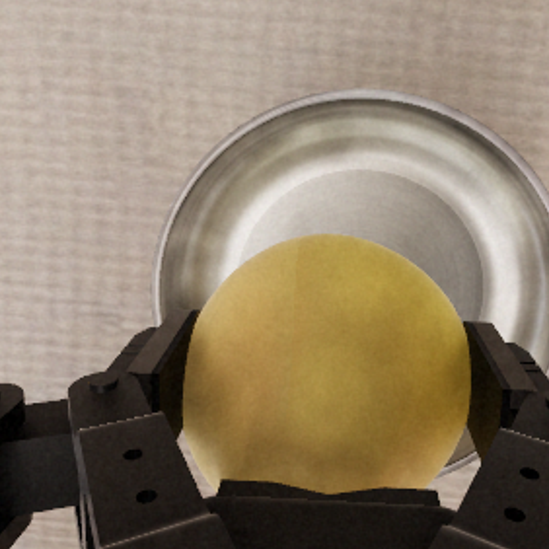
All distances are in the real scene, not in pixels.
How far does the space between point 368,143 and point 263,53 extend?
0.094m

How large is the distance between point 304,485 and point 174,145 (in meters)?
0.199

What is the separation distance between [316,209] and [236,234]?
0.095ft

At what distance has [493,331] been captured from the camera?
0.137 m

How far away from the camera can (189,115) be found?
0.266 meters

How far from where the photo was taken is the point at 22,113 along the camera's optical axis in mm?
275

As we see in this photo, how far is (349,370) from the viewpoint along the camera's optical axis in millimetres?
114

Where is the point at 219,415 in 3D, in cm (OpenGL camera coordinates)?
(-1.1, -2.7, -12.0)

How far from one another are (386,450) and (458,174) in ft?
0.353

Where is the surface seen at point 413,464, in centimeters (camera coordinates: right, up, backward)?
(2.8, -3.8, -12.0)

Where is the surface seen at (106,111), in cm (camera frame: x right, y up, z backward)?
(-7.7, 7.6, -27.0)

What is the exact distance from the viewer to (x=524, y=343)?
0.199 meters

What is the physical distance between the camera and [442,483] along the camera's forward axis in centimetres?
31.0

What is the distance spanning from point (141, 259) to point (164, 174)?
0.044 m

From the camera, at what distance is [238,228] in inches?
7.95

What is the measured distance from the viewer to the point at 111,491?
0.249ft

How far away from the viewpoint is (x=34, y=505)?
0.108m
